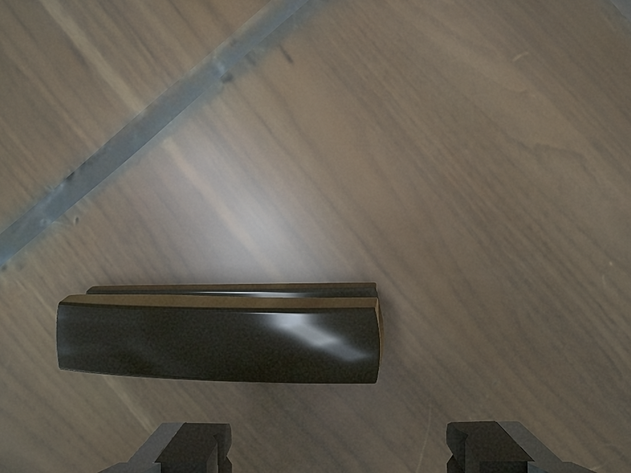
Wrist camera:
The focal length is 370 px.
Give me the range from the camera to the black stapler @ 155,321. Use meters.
Approximately 0.151 meters.

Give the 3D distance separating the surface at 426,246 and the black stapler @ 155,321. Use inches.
About 5.5 inches apart.

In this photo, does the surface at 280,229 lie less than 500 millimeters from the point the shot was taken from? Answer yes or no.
Yes.

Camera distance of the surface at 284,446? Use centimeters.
Around 20.1 centimeters.

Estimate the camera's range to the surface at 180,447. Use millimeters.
Roughly 70 millimeters from the viewpoint.

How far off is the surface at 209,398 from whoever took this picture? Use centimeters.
Looks like 20.1 centimeters.

